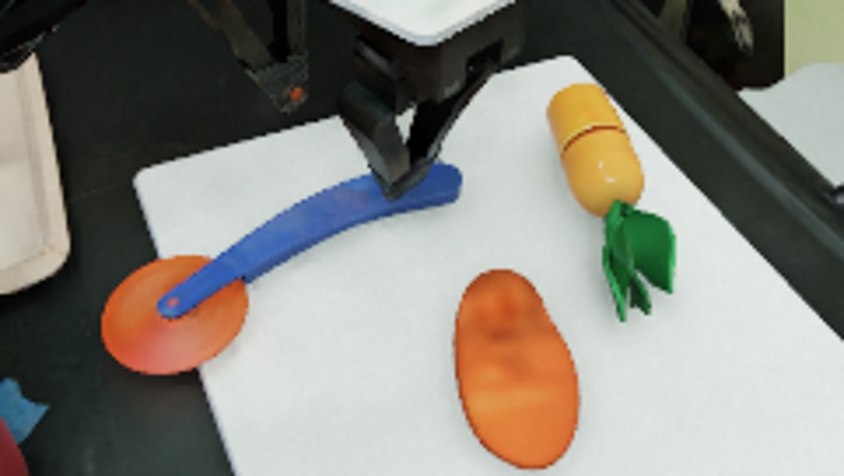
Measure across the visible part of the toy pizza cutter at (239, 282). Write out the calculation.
True span ≈ 18.0 cm
Endpoints: (108, 348), (461, 171)
Span in pixels = √((461 - 108)² + (348 - 171)²) = 395 px
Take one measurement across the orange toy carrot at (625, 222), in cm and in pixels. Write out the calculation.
True span ≈ 8.1 cm
Endpoints: (592, 133), (649, 283)
Span in pixels = √((649 - 592)² + (283 - 133)²) = 160 px
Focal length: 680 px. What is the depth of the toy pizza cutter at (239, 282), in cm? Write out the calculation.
Distance = focal length · true span / span in pixels = 680 · 18.0 / 395 = 31.0 cm
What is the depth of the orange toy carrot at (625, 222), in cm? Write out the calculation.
Distance = focal length · true span / span in pixels = 680 · 8.1 / 160 = 34.4 cm
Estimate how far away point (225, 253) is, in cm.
30.9
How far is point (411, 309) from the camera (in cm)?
31.5
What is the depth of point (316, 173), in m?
0.360
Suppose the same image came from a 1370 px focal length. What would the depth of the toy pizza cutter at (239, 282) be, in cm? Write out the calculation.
Distance = focal length · true span / span in pixels = 1370 · 18.0 / 395 = 62.4 cm
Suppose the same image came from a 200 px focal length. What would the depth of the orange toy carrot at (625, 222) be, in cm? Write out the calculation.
Distance = focal length · true span / span in pixels = 200 · 8.1 / 160 = 10.1 cm
